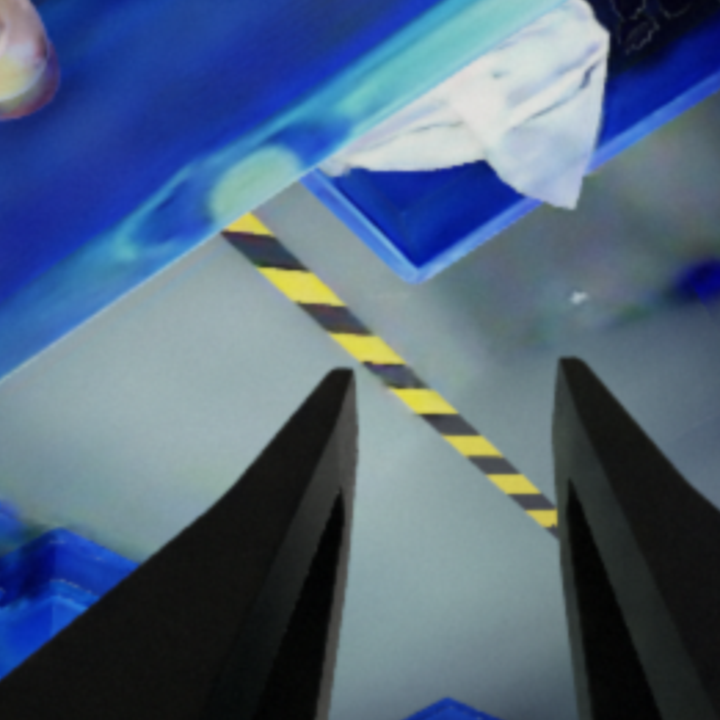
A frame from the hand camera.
what is the distance from camera to the spot at (139, 56) minus the distance to the spot at (346, 128)
39 mm.

between the spot at (280, 481) and the spot at (547, 6) which is further from camera
The spot at (547, 6).

Seen from the camera, which is farther off, the spot at (398, 28) or the spot at (324, 575)?
The spot at (398, 28).

